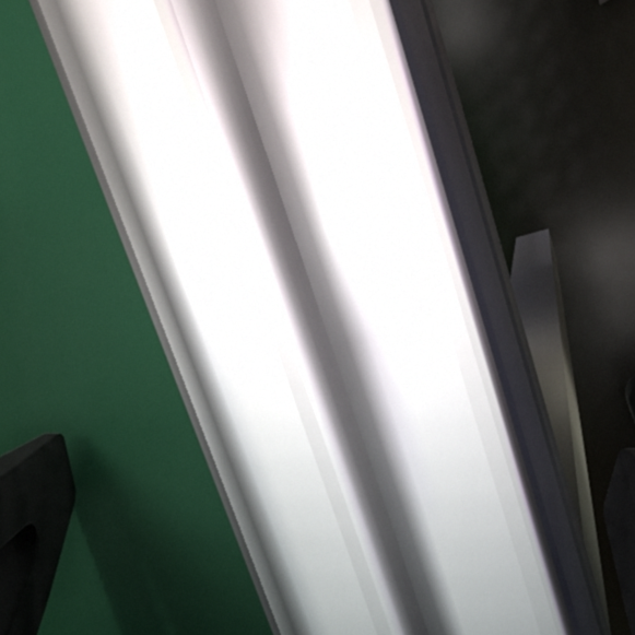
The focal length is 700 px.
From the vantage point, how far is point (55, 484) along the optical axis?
11.1 centimetres

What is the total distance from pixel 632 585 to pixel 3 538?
0.091m

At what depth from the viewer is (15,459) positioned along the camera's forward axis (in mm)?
100

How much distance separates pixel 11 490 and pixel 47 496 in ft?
0.042

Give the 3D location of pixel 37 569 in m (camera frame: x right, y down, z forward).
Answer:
(-0.042, 0.038, 0.105)

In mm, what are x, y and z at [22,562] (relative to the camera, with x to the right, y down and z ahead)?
(-43, 36, 103)

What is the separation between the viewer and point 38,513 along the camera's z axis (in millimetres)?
105

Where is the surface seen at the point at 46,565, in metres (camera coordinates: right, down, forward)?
(-0.042, 0.038, 0.108)

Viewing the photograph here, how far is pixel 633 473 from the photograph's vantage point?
105 millimetres

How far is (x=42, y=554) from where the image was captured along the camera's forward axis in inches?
4.18

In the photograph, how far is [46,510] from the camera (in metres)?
0.108

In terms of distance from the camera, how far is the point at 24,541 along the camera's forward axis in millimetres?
105

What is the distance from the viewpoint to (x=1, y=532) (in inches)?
3.70

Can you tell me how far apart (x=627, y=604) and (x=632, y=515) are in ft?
0.046

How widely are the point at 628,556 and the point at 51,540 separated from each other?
0.293 ft

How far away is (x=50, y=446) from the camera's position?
0.109 metres
